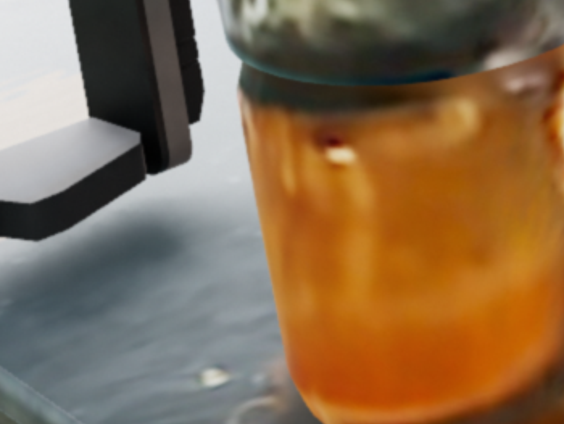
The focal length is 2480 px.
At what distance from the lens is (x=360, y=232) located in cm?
33.5

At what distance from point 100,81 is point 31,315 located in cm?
4.9

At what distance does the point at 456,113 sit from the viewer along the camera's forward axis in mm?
326

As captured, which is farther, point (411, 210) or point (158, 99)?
point (158, 99)

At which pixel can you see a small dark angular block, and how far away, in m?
(84,158), 0.426 m

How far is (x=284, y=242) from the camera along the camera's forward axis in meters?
0.347

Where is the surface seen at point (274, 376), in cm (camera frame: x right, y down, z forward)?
(-0.1, 2.5, 38.0)

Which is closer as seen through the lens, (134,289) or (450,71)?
(450,71)

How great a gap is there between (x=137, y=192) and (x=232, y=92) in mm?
47

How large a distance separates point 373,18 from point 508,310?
4.7cm

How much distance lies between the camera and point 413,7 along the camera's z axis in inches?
12.52

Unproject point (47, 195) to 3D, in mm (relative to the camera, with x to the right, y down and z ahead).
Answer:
(-39, -3, 411)

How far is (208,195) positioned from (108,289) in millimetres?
37

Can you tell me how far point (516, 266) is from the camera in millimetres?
336

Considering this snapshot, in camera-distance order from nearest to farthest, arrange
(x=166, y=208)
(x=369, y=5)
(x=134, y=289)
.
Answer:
(x=369, y=5), (x=134, y=289), (x=166, y=208)

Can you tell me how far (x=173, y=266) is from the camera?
420 mm

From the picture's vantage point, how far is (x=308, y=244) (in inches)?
13.47

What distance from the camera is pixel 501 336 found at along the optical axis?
13.34 inches
